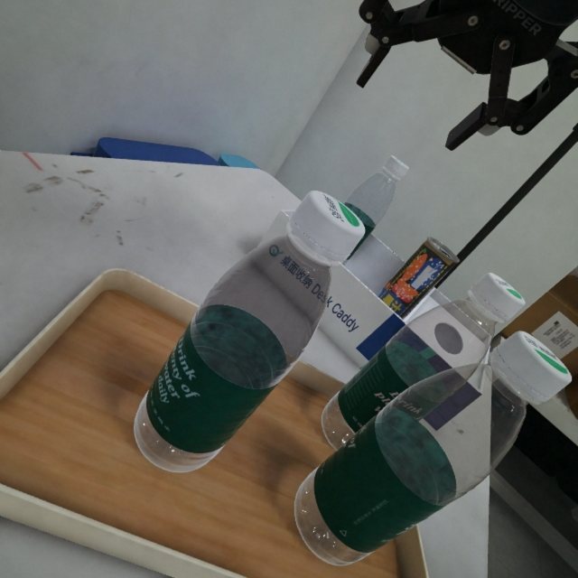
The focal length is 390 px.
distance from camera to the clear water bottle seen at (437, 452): 19.7 centimeters
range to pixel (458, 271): 107.7 centimeters
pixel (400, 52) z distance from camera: 101.2 centimeters
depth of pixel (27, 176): 38.8 centimeters
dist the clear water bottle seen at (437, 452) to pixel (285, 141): 107.8 centimeters
